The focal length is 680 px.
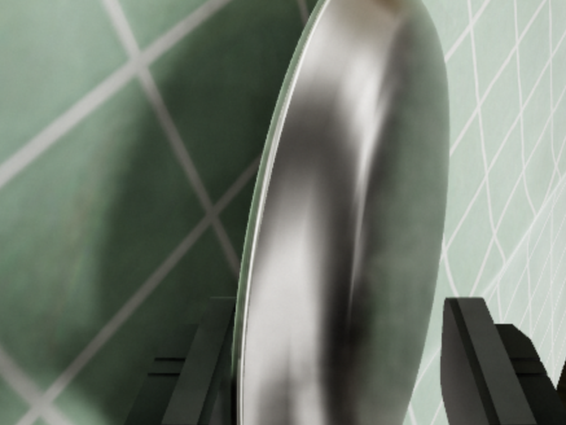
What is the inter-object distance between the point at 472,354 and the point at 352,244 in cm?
2.6

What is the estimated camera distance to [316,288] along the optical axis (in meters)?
0.109

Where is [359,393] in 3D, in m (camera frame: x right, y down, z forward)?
(0.014, 0.033, 0.128)

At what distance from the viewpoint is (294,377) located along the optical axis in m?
0.110

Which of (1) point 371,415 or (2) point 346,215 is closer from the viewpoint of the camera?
(2) point 346,215

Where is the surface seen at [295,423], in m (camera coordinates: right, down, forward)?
(0.002, 0.034, 0.114)

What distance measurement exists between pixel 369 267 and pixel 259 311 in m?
0.027

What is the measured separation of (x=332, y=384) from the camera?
0.116 metres

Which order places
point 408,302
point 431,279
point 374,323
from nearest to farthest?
point 374,323
point 408,302
point 431,279

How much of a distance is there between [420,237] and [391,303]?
0.091 ft

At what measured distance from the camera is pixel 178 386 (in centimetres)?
10.5

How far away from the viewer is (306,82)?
0.108 meters

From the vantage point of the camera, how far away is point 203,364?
109 mm

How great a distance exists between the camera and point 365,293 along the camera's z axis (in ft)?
0.400

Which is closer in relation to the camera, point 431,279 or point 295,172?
point 295,172

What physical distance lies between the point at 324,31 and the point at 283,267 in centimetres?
4.1

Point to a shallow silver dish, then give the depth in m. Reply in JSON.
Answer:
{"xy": [360, 49], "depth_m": 0.118}

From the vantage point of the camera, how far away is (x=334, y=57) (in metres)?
0.113
